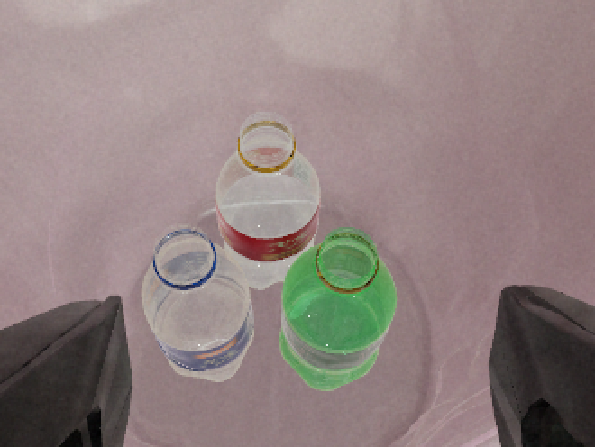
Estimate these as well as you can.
[INFO] depth excess of the green plastic bottle near (330, 350) over pixel (586, 437) (cm): 29.4
[INFO] camera range to pixel (530, 386) (cm): 6.6
[INFO] farther from camera (pixel (235, 249) vs pixel (523, 363)): pixel (235, 249)
[INFO] est. distance pixel (530, 386) to the green plastic bottle near (330, 350) (cm): 28.5
